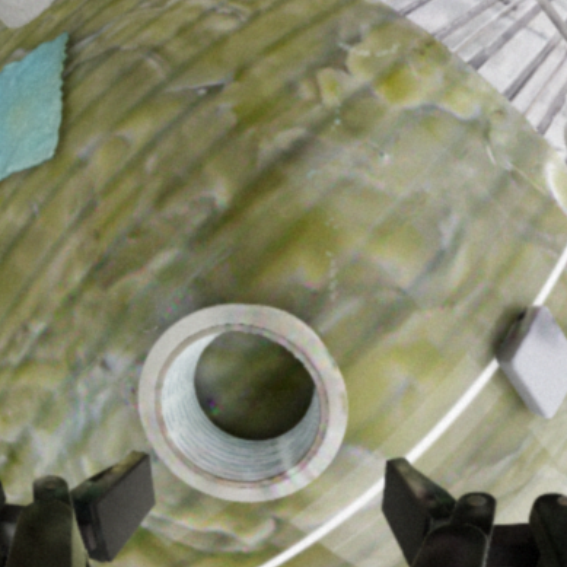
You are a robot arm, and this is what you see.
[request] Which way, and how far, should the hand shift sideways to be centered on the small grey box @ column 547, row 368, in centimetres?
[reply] Close to 17.7 centimeters right.
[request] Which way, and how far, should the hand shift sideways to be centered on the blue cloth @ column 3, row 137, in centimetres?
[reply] Close to 25.9 centimeters left.
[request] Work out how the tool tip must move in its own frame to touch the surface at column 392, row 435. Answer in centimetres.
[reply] Move 7.3 centimeters right, 2.4 centimeters down and 9.5 centimeters forward.
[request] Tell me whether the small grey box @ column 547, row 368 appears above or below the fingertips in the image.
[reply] The small grey box @ column 547, row 368 appears above the fingertips in the image.
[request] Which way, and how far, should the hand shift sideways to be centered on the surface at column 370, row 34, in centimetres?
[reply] Close to 7.4 centimeters right.
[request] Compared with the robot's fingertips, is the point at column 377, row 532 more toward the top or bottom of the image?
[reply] The point at column 377, row 532 is nearer the bottom of the image than the robot's fingertips.
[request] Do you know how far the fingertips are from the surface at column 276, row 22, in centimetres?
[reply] Around 30.3 centimeters to the surface at column 276, row 22.
